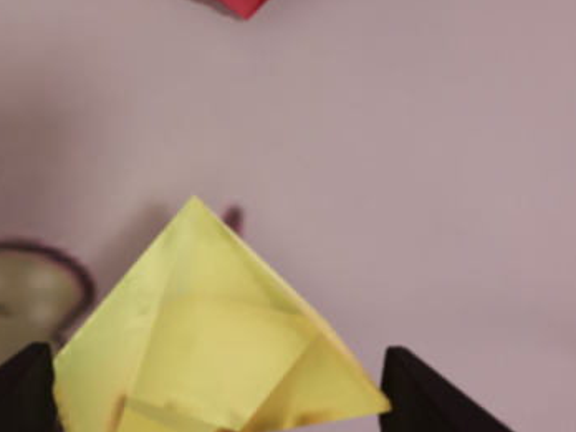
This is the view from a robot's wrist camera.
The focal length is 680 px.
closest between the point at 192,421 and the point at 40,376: point at 40,376
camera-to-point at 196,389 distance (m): 0.11
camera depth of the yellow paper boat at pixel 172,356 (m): 0.11
